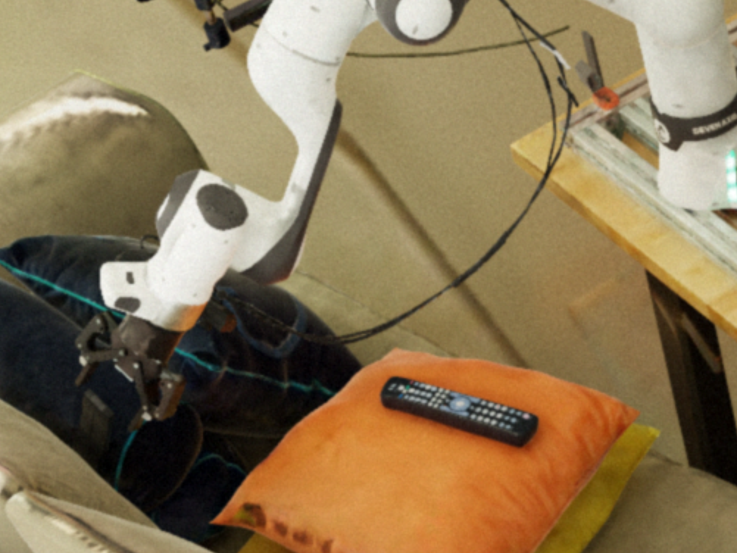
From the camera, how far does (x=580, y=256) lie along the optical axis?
5.75 meters

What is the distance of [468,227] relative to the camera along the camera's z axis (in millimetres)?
5870

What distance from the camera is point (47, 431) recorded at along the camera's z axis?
450.3cm

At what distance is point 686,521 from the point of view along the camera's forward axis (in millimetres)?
4571

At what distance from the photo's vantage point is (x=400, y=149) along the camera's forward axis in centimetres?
606.8

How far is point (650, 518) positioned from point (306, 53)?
0.80m

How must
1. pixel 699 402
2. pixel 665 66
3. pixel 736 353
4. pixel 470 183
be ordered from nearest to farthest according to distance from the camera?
pixel 665 66 < pixel 699 402 < pixel 736 353 < pixel 470 183

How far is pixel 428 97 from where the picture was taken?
6161mm

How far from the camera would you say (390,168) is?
19.798 ft

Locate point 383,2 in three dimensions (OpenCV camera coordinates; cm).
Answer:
(1.8, -32.7, 421.8)

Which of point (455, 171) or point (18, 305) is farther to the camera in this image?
point (455, 171)

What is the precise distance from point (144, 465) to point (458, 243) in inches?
54.98

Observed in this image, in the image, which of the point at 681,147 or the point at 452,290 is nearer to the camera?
the point at 681,147

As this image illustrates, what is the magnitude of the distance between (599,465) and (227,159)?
1.79 metres

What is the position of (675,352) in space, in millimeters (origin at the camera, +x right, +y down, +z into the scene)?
(406, 100, 4675)

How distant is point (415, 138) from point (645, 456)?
1.48 meters

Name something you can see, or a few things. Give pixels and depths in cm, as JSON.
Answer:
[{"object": "black remote", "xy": [514, 424], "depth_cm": 443.0}]

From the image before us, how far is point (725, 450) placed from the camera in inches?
187.35
